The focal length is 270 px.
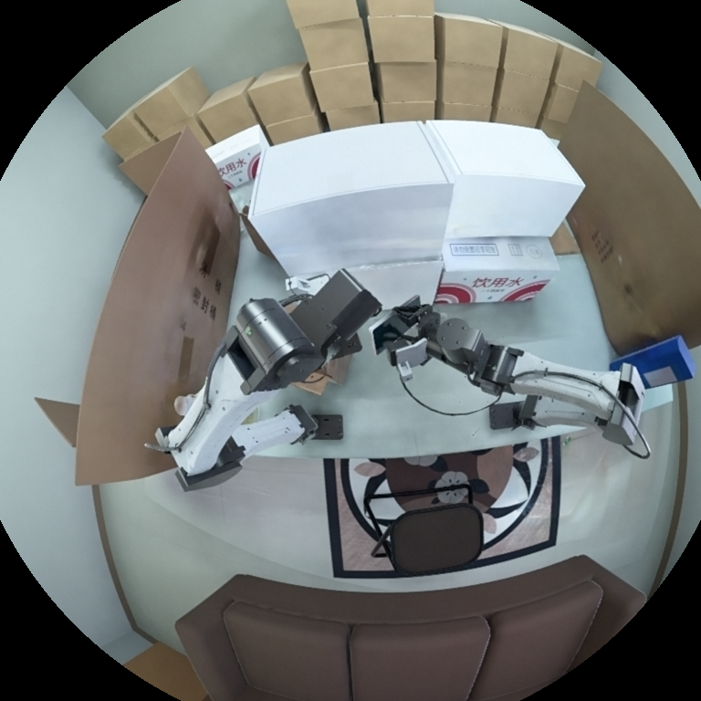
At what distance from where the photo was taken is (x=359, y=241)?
1.662ft

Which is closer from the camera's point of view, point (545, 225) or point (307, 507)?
point (545, 225)

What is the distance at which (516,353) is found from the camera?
1.275 feet

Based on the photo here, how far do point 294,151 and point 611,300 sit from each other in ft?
3.383

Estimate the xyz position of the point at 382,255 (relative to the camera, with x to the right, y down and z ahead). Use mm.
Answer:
(71, -208, 556)

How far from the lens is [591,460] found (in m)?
0.932

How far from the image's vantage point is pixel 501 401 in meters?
0.666

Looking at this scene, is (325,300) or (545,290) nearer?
(325,300)

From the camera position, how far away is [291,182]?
413mm

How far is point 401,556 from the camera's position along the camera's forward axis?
2.489ft

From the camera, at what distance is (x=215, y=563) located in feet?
3.653

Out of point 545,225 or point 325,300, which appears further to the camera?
point 545,225

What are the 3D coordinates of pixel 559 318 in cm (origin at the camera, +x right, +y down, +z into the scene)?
(67.8, -10.5, 68.4)

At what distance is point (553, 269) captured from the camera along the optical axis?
1.776ft

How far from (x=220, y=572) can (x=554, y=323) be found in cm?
207.7

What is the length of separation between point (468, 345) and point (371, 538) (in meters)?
1.129

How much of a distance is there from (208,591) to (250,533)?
2.299 ft
